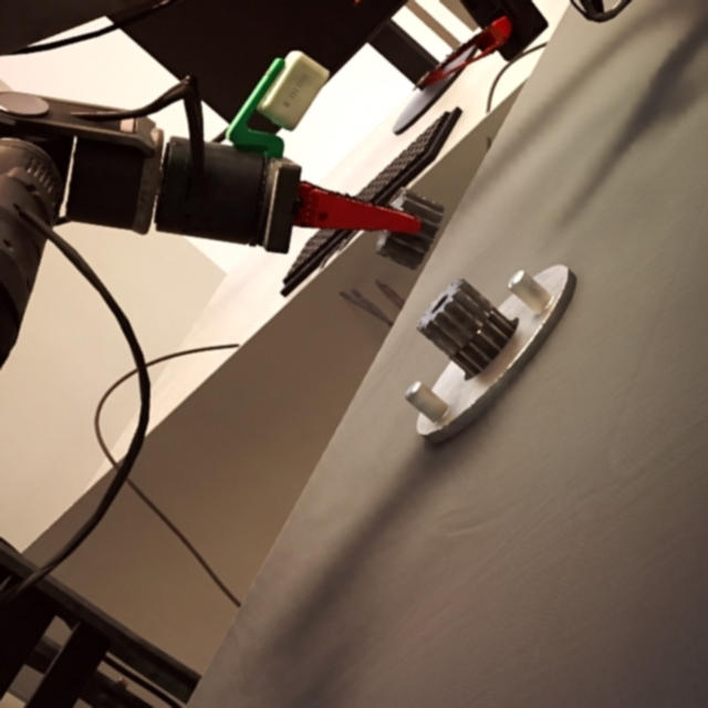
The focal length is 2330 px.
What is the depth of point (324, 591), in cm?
139.2
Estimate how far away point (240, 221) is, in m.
1.355
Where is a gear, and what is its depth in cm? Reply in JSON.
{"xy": [455, 306], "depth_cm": 141.6}
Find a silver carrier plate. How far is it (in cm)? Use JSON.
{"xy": [454, 393], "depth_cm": 143.9}
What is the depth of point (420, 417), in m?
1.466
